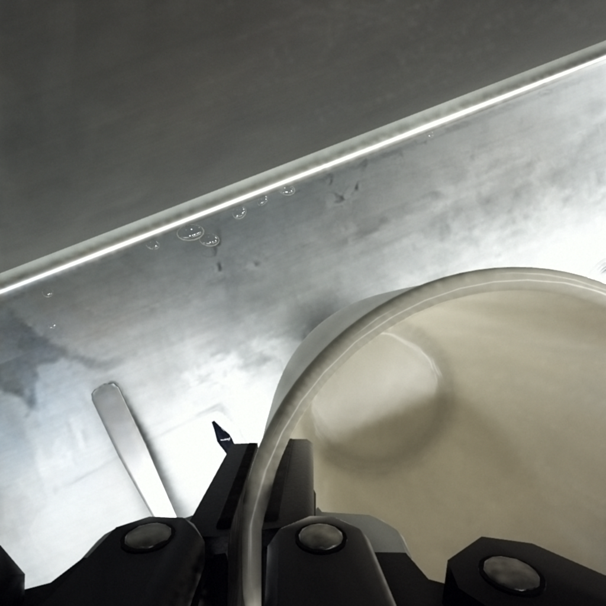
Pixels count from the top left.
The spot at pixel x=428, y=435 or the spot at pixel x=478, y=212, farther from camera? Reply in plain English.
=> That's the spot at pixel x=478, y=212.
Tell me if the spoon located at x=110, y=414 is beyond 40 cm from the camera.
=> No.
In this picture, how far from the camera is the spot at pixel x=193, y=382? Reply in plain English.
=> The depth is 17.6 cm.
